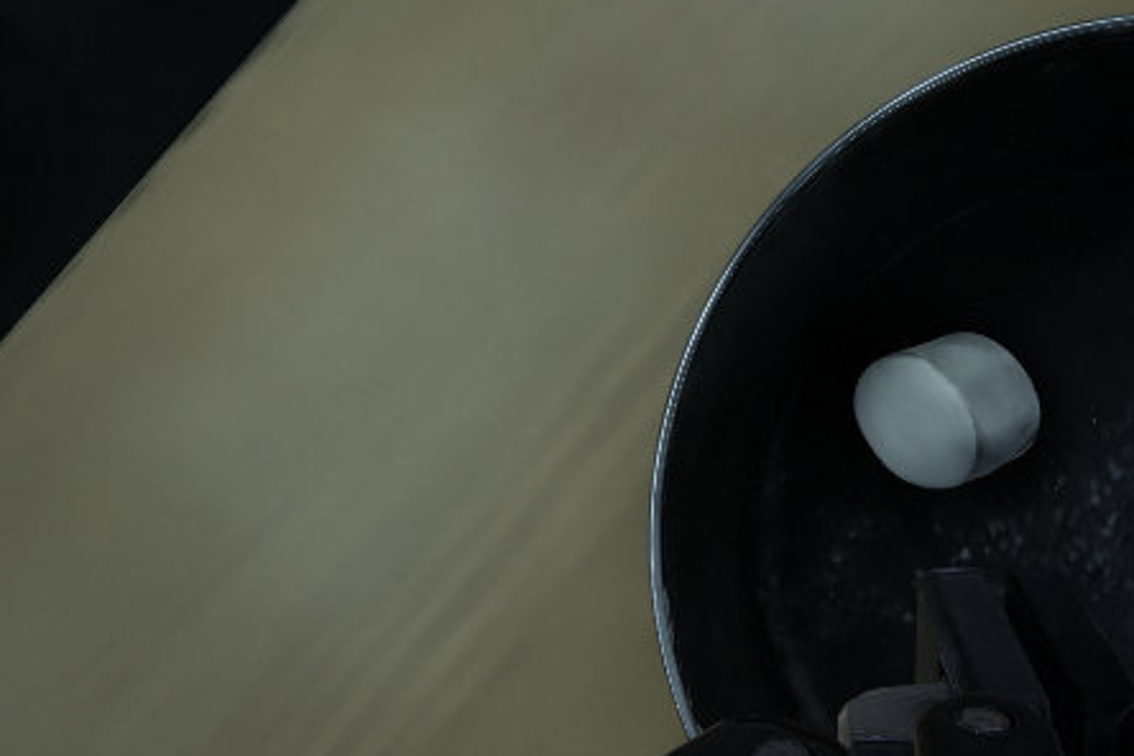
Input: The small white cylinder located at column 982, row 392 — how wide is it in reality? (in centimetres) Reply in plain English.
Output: The estimated width of the small white cylinder located at column 982, row 392 is 3.5 centimeters.
